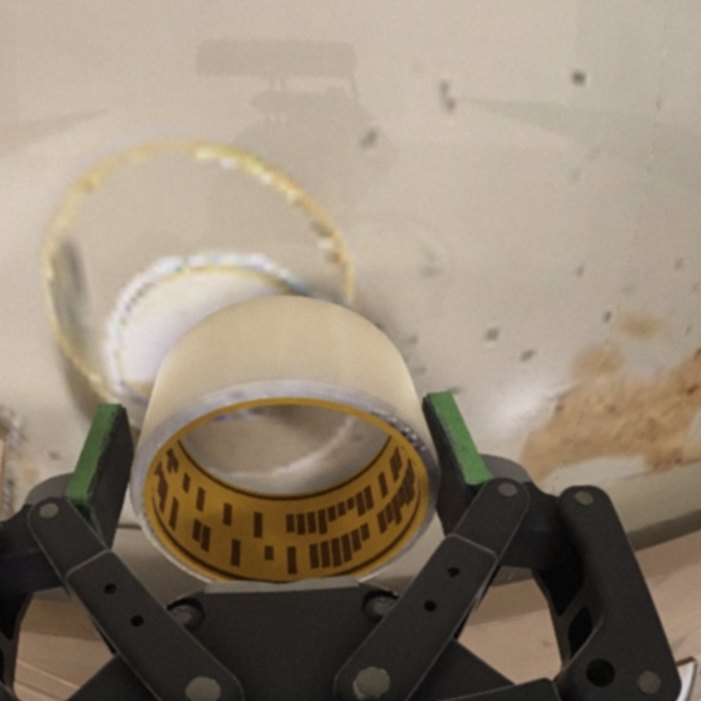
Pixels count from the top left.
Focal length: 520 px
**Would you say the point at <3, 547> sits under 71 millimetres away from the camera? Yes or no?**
no

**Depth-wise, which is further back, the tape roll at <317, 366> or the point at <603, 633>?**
the tape roll at <317, 366>

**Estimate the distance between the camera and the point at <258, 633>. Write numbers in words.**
eighty-four millimetres

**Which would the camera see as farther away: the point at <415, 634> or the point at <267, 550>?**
the point at <267, 550>

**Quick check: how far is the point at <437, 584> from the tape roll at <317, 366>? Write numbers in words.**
fifty-five millimetres

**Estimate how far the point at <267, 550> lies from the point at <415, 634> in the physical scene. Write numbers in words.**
ninety-nine millimetres

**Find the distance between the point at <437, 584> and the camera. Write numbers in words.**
eighty-eight millimetres

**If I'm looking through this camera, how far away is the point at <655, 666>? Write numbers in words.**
seventy-two millimetres

